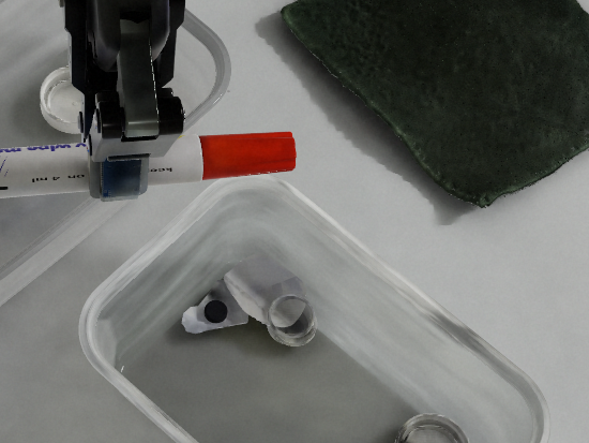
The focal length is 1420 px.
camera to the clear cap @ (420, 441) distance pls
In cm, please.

Estimated at 60.2 centimetres.

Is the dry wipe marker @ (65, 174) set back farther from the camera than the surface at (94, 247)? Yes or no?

No.

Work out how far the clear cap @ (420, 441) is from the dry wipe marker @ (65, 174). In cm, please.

My estimate is 19.2 centimetres.

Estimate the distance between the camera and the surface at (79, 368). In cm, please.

About 60.3 centimetres from the camera.

